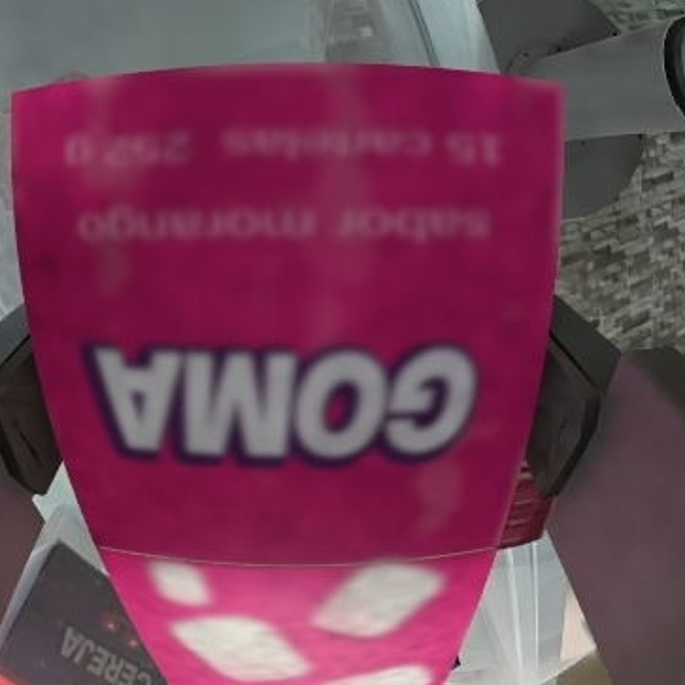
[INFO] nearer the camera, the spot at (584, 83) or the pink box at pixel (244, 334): The pink box at pixel (244, 334).
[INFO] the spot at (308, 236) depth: 0.037 m.
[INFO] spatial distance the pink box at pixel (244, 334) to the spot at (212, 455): 0.015 m.
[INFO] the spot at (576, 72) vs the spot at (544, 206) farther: The spot at (576, 72).
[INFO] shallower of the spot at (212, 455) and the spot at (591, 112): The spot at (212, 455).
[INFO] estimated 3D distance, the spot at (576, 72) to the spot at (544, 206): 0.753 m.
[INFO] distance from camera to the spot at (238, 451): 0.045 m.
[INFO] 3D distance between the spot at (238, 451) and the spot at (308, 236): 0.024 m.
